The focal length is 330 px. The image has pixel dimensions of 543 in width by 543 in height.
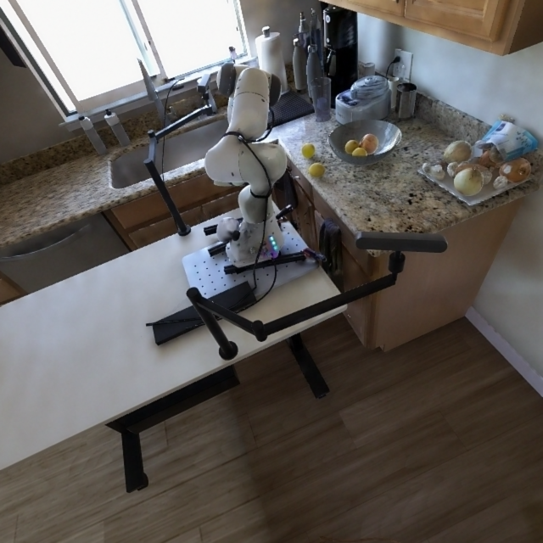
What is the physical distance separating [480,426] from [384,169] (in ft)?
4.066

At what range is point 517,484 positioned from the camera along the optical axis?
1.351 meters

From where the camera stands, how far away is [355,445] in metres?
1.553

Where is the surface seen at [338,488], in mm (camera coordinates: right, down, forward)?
(295, 959, 1458)

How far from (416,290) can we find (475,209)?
43.8 cm

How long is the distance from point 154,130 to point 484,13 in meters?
1.772

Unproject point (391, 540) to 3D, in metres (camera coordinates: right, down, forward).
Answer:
(0.477, 1.070, 1.309)

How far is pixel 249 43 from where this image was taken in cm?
191.3

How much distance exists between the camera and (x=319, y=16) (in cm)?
194.4

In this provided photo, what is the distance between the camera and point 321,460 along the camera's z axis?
5.048 feet

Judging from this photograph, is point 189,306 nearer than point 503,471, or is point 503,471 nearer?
point 189,306

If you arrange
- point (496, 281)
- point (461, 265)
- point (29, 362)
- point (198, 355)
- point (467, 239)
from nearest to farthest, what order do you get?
point (198, 355), point (29, 362), point (467, 239), point (461, 265), point (496, 281)

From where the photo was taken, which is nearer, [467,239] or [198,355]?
[198,355]

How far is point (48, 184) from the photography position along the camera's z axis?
6.065ft

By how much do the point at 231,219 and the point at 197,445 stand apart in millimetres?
1225

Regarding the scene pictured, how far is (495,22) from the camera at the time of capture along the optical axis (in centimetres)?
76.3

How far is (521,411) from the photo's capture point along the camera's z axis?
4.967 feet
